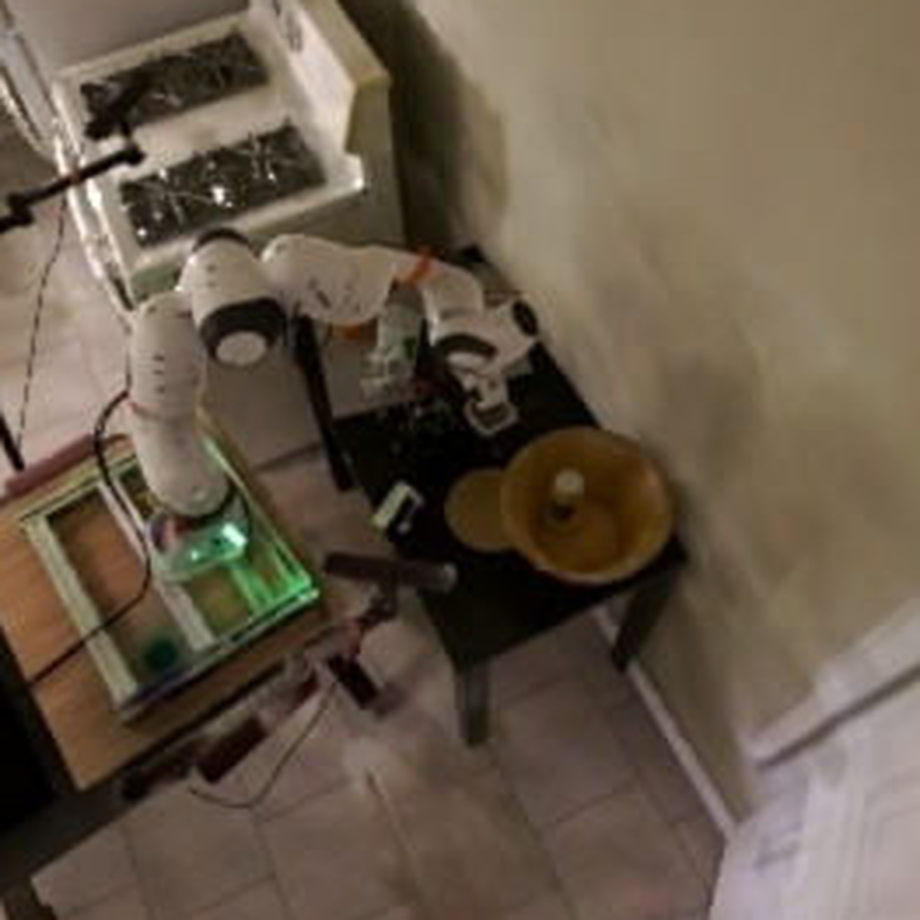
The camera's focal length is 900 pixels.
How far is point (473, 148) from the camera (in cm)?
192.6
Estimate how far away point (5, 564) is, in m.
1.817
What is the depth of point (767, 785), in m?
1.808
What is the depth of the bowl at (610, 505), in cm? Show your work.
Real size ≈ 30.9 cm
Edge pixels: (500, 505), (674, 505)
Apparent size = 674 - 500 = 174 px
Distance from the camera = focal length × real size / apparent size = 900 × 30.9 / 174 = 159.8 cm
